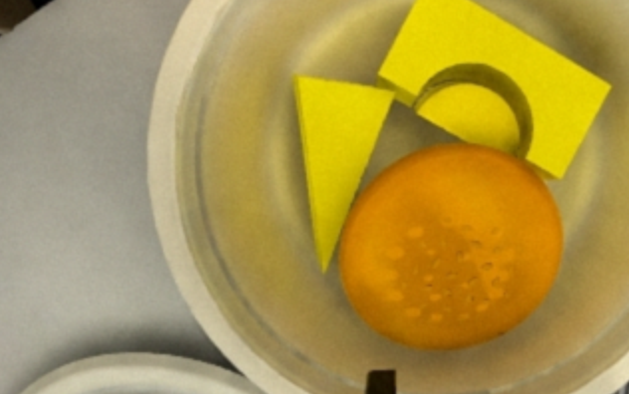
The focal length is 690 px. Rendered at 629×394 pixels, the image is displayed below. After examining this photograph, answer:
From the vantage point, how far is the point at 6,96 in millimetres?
252

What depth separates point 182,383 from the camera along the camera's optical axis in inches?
9.65

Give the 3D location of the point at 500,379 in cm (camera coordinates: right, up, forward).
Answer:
(5.8, -5.7, 20.5)

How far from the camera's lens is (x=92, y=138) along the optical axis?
25.1cm

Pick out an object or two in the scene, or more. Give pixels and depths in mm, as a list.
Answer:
- small yellow block [474,108]: 202 mm
- yellow arch block [460,36]: 195 mm
- toy bun [450,261]: 196 mm
- yellow wedge block [331,140]: 204 mm

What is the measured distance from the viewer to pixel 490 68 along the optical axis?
19.7cm

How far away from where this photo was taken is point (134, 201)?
0.253 metres

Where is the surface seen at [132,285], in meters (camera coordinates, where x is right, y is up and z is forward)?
(-0.063, -0.033, 0.259)

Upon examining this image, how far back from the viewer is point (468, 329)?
0.207 metres

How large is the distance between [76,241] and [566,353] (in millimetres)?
171

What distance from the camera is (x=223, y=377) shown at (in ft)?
0.803

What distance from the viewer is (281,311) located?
0.216 meters
